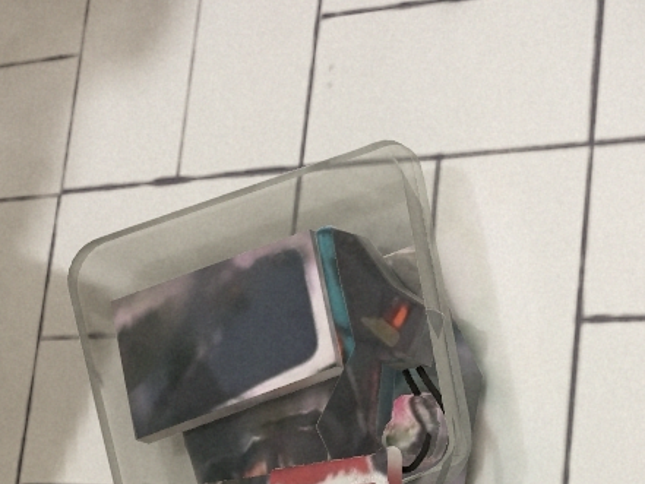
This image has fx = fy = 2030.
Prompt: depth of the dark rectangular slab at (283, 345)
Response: The distance between the camera and the dark rectangular slab at (283, 345) comes out to 3.9 ft.

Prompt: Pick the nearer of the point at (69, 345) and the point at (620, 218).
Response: Of the point at (69, 345) and the point at (620, 218), the shallower in depth is the point at (620, 218).

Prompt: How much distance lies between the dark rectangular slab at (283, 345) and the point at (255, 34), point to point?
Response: The 3D distance between the dark rectangular slab at (283, 345) and the point at (255, 34) comes to 0.8 ft.

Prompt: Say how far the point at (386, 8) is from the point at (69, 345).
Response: The segment joining the point at (386, 8) and the point at (69, 345) has a length of 1.0 ft.

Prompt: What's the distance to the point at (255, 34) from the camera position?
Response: The photo places the point at (255, 34) at a depth of 4.3 ft.

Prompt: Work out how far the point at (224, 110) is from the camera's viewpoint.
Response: The estimated depth of the point at (224, 110) from the camera is 4.3 ft.

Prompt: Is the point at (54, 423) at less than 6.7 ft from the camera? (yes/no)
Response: Yes.

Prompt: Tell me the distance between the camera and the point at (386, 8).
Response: Relative to the camera, the point at (386, 8) sits at a depth of 4.1 ft.

